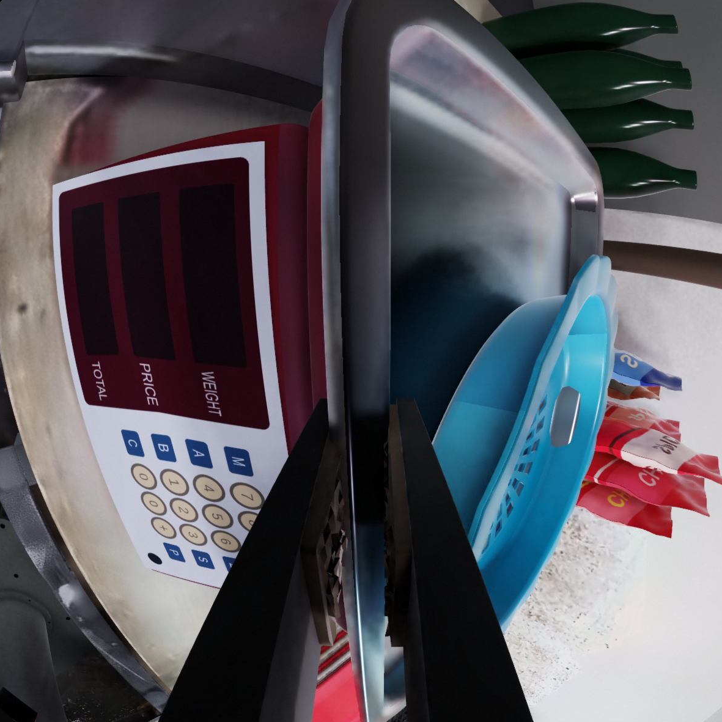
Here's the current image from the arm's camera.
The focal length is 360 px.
[request] need to line up on the blue round plastic basket at (519, 550), how much each way
Reply in plain English.
[reply] Roughly 10.3 cm to the right and 14.8 cm down.
[request] Along the approach axis only, how far from the fingertips to the blue packet at (626, 367)? Reply in plain English.
[reply] Approximately 27.4 cm.
[request] Compute the distance between the fingertips and the packet at (609, 437). Reply in plain English.
[reply] About 42.8 cm.
[request] Depth estimate for the blue round plastic basket at (519, 550), please. Reply in plain English.
[reply] Close to 22.6 cm.
[request] What's the sideways correction so the jaws line up with the blue packet at (626, 367)? Reply in plain English.
[reply] Maybe 29.9 cm to the right.
